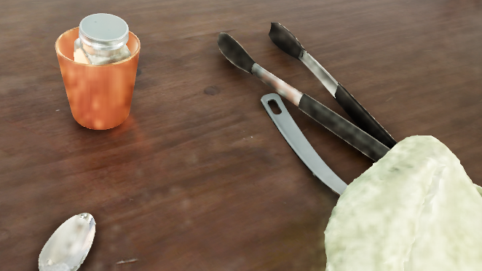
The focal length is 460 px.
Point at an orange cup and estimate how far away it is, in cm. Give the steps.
Pixel: (110, 105)
Edges: (61, 75), (134, 82)
Size in pixels = sqrt((134 - 61)^2 + (82 - 75)^2) = 73 px
Real size ≈ 6.6 cm
Distance = focal length * real size / size in pixels = 460 * 6.6 / 73 = 41.6 cm
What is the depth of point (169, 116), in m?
0.483
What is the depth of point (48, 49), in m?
0.567
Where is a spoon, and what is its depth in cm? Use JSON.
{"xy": [77, 239], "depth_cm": 34.3}
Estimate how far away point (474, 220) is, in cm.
31.4
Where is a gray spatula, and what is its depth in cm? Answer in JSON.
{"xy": [285, 122], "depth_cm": 48.7}
